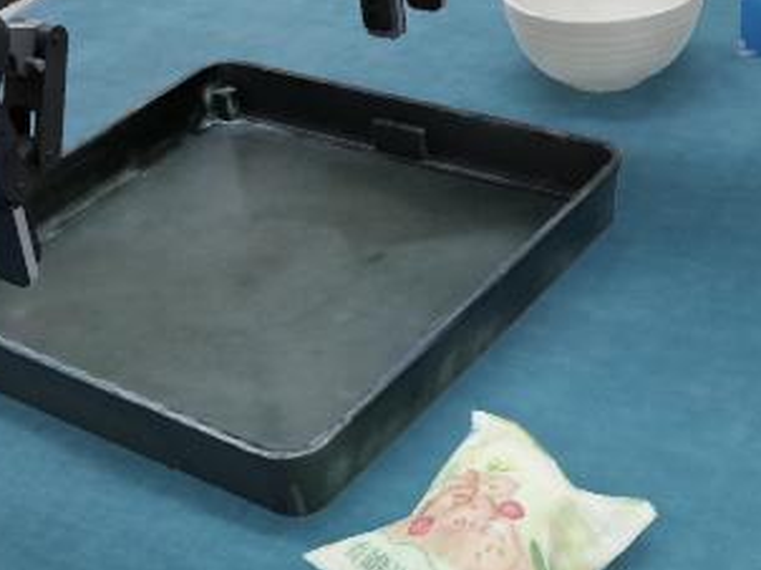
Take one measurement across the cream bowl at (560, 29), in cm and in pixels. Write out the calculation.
Actual size ≈ 10.6 cm
Opposite edges: (509, 17), (698, 17)
Size in pixels = 698 - 509 = 189 px
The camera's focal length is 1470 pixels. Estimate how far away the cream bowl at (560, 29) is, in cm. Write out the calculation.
Distance = focal length × actual size / size in pixels = 1470 × 10.6 / 189 = 82.4 cm
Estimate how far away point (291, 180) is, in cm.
82.5
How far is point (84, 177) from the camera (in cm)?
83.0
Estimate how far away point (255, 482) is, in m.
0.59
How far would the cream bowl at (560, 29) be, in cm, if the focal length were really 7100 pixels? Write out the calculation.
Distance = focal length × actual size / size in pixels = 7100 × 10.6 / 189 = 398.2 cm
